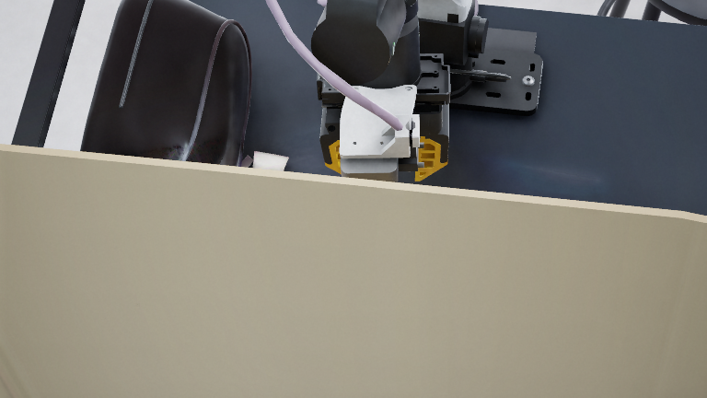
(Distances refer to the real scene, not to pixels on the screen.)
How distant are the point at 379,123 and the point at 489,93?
1.571ft

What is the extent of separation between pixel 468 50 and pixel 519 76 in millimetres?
120

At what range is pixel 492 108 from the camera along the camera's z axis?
171.0 centimetres

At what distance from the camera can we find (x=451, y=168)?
5.539ft

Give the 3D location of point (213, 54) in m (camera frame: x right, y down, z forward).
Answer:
(-0.133, -0.136, 1.619)

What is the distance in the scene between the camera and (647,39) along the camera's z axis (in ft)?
5.749

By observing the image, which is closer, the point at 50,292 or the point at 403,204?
the point at 403,204

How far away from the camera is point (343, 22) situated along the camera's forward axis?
117.8cm

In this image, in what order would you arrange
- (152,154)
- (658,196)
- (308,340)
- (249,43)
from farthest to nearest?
(249,43) > (658,196) > (152,154) > (308,340)

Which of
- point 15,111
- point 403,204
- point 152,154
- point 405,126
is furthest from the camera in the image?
point 15,111

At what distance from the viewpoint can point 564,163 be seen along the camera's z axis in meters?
1.684

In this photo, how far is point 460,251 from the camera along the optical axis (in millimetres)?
1146

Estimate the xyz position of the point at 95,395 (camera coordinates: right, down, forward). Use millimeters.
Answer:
(-224, 171, 1484)

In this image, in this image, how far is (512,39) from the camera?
1.760 meters

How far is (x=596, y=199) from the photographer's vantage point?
1.661 metres

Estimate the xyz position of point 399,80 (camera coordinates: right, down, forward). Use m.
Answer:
(0.034, -0.089, 1.287)

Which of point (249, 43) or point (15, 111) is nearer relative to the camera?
point (249, 43)

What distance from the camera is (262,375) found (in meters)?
1.399

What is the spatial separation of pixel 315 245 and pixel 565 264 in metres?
0.171

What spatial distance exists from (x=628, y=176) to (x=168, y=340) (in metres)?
0.538

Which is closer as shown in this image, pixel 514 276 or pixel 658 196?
pixel 514 276

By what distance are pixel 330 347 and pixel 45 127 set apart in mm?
374

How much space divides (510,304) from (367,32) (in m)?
0.217
